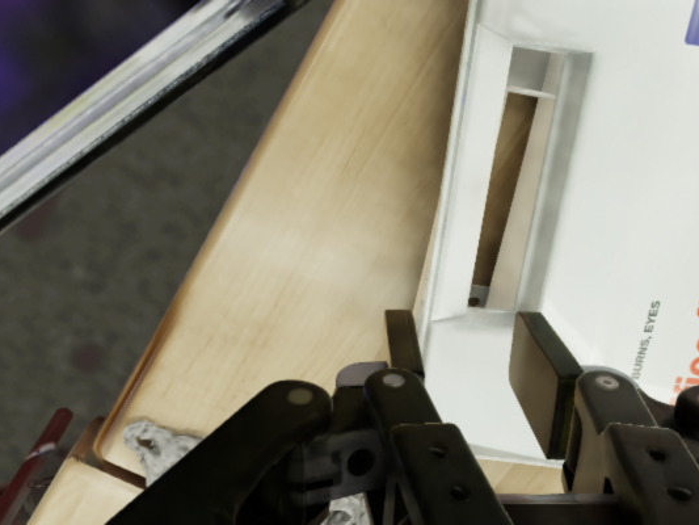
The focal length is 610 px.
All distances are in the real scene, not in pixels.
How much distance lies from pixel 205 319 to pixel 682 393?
0.781 feet

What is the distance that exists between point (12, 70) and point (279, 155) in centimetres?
22.5

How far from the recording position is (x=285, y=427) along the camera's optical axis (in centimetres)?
10.6

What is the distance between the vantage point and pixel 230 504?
0.088 meters

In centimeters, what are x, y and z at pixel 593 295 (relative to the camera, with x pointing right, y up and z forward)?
(9.7, -1.3, 24.0)

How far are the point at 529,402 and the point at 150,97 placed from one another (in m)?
0.294

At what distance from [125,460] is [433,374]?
185 mm

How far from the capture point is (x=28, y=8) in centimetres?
38.6

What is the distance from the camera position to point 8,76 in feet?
1.309

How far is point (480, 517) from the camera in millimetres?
79

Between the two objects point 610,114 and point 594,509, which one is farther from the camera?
point 610,114

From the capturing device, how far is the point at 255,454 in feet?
0.323

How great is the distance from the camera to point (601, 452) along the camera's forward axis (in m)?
0.102

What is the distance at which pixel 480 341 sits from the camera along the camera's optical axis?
0.841ft

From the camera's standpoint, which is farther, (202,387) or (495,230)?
(202,387)

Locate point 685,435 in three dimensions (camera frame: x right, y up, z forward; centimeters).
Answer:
(6.4, -3.3, 11.5)

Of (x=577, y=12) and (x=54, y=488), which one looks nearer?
(x=577, y=12)
